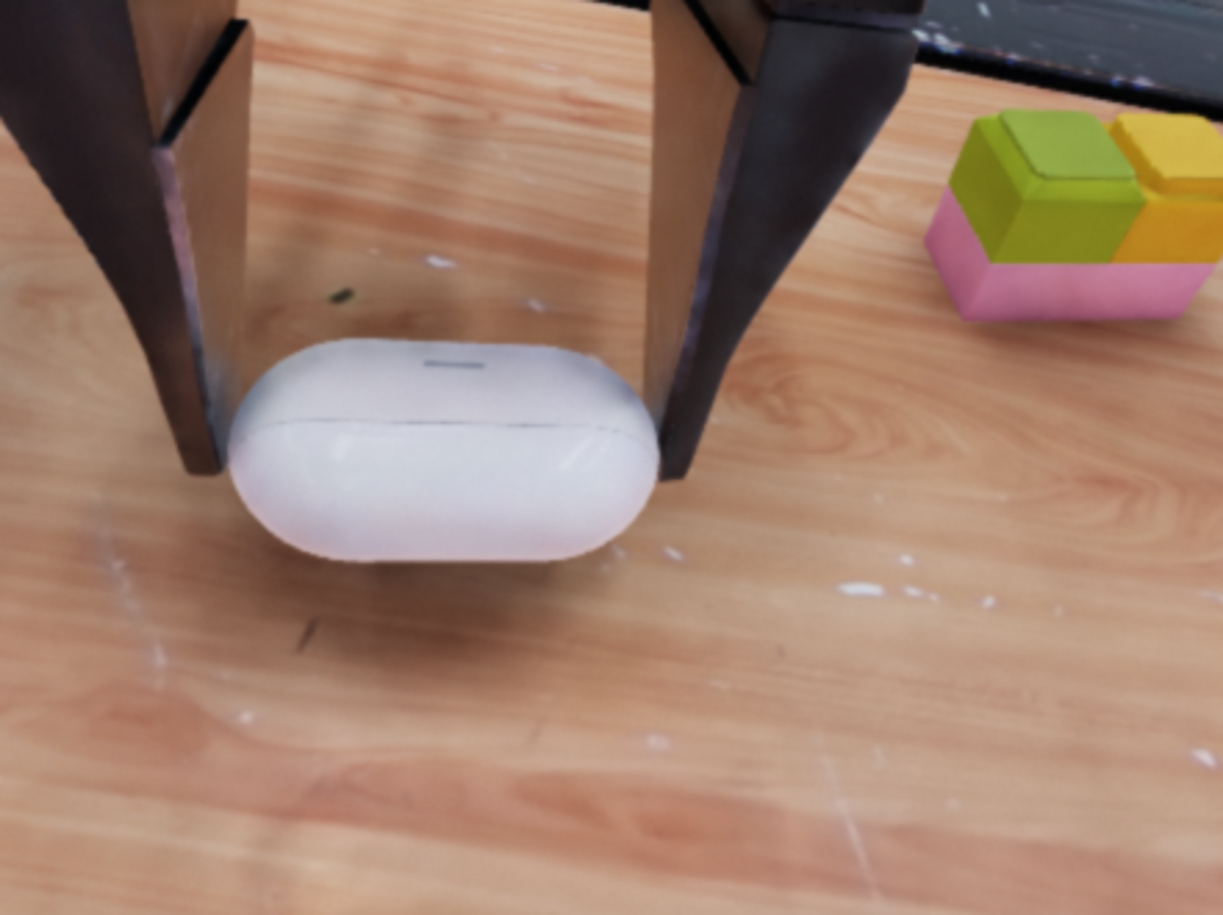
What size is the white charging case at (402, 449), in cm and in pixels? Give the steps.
Real size: about 6.6 cm
Endpoints: (228, 449), (657, 449)
Apparent size = 657 - 228 = 429 px
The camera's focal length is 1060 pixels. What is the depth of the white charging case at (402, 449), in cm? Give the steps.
Depth = focal length * real size / apparent size = 1060 * 6.6 / 429 = 16.3 cm
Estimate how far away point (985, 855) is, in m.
0.181
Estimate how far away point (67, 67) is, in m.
0.126
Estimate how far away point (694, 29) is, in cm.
16.6
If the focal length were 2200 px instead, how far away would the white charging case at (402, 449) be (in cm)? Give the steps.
Depth = focal length * real size / apparent size = 2200 * 6.6 / 429 = 33.8 cm
